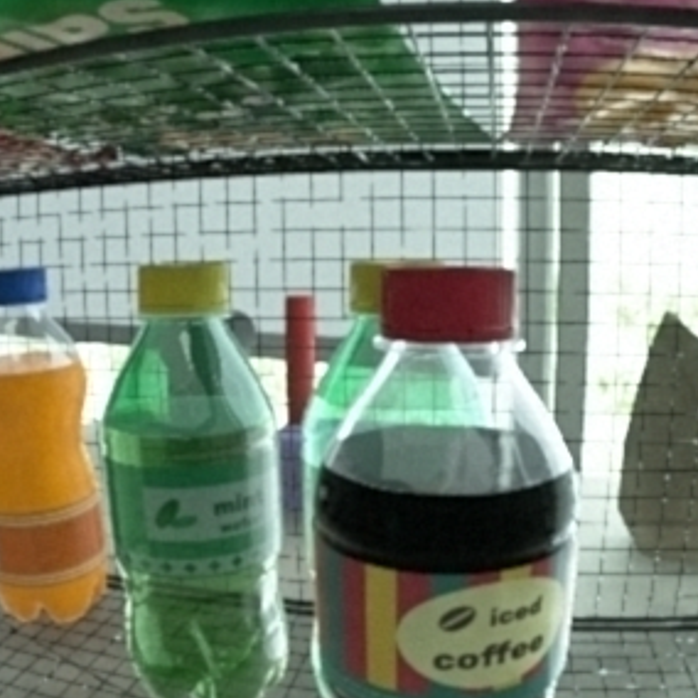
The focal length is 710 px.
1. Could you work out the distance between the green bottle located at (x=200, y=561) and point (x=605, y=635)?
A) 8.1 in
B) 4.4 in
A
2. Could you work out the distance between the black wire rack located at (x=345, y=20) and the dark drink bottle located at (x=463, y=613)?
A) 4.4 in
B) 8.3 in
A
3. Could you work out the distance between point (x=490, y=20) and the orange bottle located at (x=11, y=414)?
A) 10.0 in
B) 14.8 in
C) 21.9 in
A
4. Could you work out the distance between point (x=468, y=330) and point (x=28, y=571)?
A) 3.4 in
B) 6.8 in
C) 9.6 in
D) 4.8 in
C
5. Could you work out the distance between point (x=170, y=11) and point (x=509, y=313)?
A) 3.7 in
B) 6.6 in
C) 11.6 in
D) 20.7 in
A
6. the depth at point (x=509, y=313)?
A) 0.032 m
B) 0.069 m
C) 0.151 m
C
